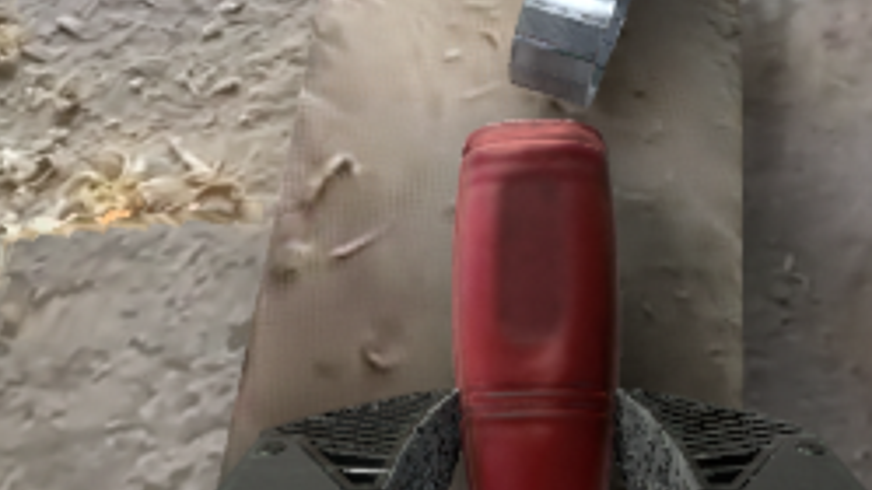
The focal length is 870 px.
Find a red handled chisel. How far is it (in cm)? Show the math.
Location: (544, 481)
Opposite edges: (458, 393), (616, 393)
Apparent size = 616 − 458 = 158 px
Real size ≈ 3.2 cm
Distance from the camera = focal length × real size / apparent size = 870 × 3.2 / 158 = 17.6 cm
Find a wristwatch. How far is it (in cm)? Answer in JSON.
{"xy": [579, 8], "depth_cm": 20.2}
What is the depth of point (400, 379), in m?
0.206
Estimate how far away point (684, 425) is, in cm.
15.1
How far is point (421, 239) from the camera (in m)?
0.220
